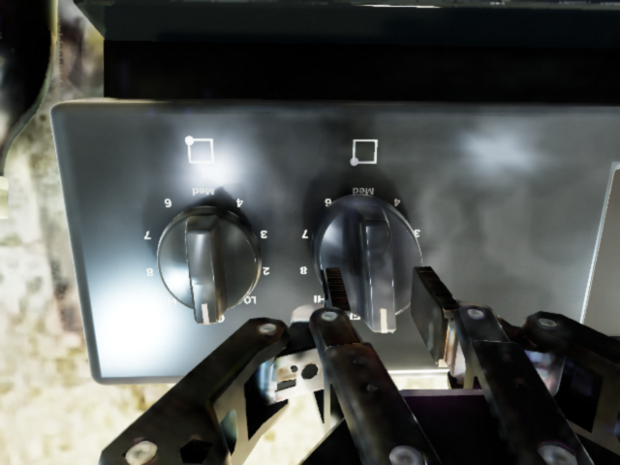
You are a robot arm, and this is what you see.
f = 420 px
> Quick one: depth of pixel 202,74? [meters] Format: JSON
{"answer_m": 0.246}
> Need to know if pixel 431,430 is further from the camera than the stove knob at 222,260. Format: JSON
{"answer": false}
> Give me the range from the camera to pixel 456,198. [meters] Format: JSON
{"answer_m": 0.196}
